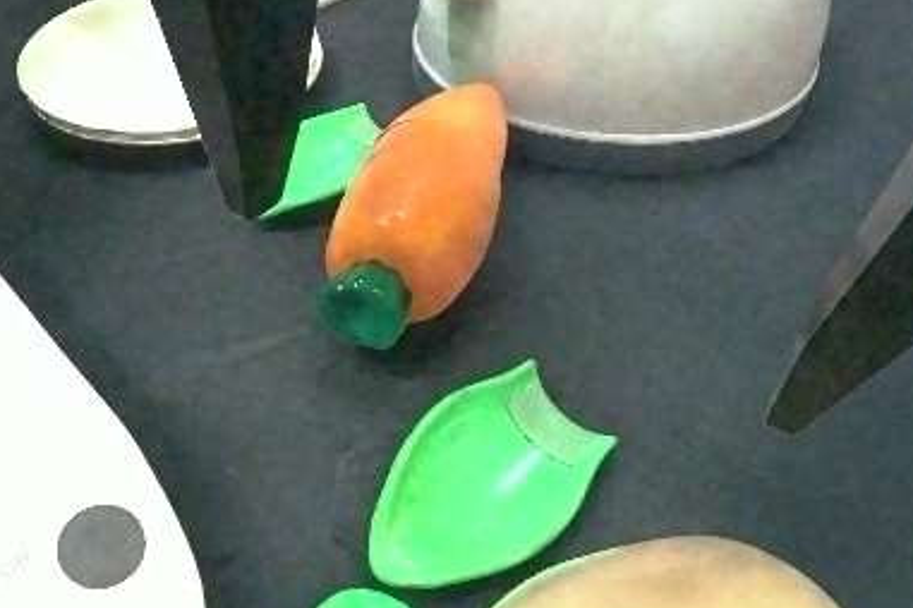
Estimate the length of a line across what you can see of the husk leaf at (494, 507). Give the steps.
True span ~ 3.2 cm
Endpoints: (413, 431), (540, 550)
Span in the image = sqrt((540 - 413)**2 + (550 - 431)**2) = 174 px
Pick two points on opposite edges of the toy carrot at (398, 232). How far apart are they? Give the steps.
True span ~ 3.5 cm
Endpoints: (338, 208), (479, 264)
Span in the image = sqrt((479 - 338)**2 + (264 - 208)**2) = 152 px
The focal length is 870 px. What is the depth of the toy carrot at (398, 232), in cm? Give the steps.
Distance from the camera = focal length * true span / span in the image = 870 * 3.5 / 152 = 20.0 cm
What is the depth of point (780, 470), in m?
0.18
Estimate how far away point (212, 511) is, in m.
0.17
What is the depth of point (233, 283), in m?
0.22
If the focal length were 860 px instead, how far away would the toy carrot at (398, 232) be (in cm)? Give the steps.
Distance from the camera = focal length * true span / span in the image = 860 * 3.5 / 152 = 19.8 cm
